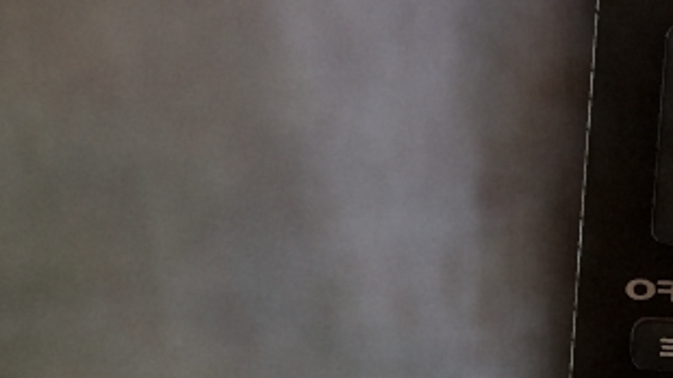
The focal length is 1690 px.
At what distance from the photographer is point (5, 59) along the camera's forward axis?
0.18 meters

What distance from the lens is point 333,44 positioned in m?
0.17

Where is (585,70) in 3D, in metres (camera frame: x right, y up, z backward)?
(0.025, 0.012, -0.172)

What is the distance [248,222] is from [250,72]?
0.051 feet

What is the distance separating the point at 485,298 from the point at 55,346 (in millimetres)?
46

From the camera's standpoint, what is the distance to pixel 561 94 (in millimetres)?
172

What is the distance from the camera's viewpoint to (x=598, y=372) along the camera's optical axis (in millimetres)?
152

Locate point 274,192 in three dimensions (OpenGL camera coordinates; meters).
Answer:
(-0.006, 0.000, -0.177)

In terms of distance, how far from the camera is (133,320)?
0.593 feet

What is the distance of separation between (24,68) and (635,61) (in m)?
0.07

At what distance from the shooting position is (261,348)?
0.18m

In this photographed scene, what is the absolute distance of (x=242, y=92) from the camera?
176 mm

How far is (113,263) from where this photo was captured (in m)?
0.18

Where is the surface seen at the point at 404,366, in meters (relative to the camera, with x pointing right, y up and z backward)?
(0.007, -0.019, -0.178)

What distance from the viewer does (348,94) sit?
6.89 inches
